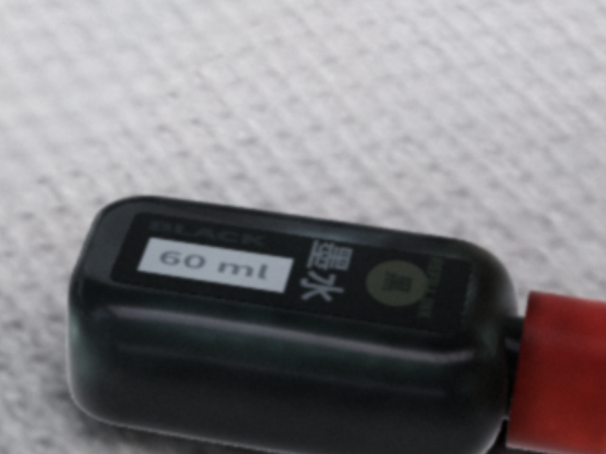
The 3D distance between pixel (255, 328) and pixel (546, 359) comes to five centimetres.
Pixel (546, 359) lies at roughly forty-two centimetres from the camera.
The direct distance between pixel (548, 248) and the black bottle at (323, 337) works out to nine centimetres.
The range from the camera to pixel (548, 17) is fifty-eight centimetres.
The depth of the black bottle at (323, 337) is forty-two centimetres.
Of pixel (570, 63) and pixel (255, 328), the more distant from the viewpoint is pixel (570, 63).
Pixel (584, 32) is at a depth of fifty-seven centimetres.
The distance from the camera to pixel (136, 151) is fifty-two centimetres.
